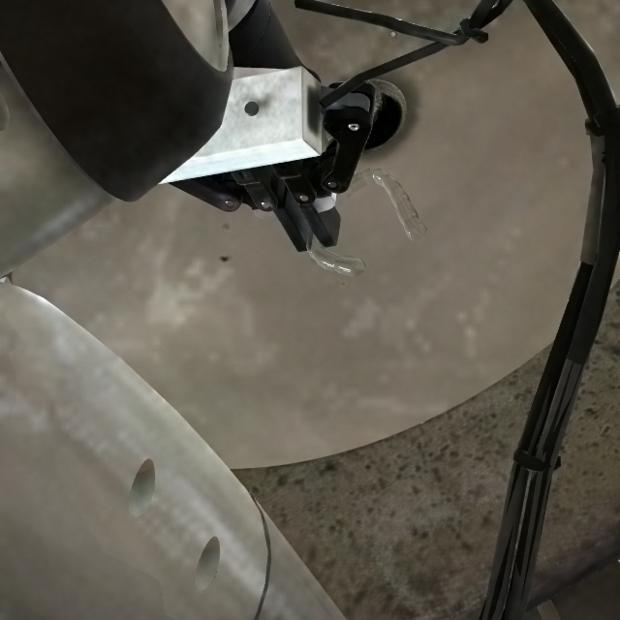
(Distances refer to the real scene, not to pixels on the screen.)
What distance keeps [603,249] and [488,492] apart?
0.515 metres

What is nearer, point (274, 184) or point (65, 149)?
point (65, 149)

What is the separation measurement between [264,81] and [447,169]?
329mm

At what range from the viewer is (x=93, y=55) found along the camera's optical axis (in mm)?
555

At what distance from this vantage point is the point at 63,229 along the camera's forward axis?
59.8 centimetres

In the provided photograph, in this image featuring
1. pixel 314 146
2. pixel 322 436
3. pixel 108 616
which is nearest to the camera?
pixel 108 616

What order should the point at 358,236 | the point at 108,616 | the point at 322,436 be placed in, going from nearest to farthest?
the point at 108,616, the point at 322,436, the point at 358,236

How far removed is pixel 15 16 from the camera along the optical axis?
0.551 m

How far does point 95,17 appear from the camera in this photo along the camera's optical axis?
55.3 centimetres

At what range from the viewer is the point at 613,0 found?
133.3cm

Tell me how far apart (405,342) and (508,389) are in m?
0.196

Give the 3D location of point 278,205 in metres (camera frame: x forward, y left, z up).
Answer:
(1.225, 0.017, 0.055)

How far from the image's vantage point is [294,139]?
1.041 metres

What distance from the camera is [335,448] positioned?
1.269m

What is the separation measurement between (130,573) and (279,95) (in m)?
0.516

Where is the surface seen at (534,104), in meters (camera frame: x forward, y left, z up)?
(1.356, -0.130, 0.120)

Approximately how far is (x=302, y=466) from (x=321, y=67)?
1.173 ft

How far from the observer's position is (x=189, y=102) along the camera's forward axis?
1.886 feet

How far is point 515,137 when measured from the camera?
135.4 cm

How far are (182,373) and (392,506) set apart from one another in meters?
0.242

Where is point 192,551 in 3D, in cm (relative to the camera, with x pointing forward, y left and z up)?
(57.6, 2.9, -6.0)

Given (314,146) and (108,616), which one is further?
(314,146)

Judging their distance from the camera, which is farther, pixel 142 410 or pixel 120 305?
pixel 120 305
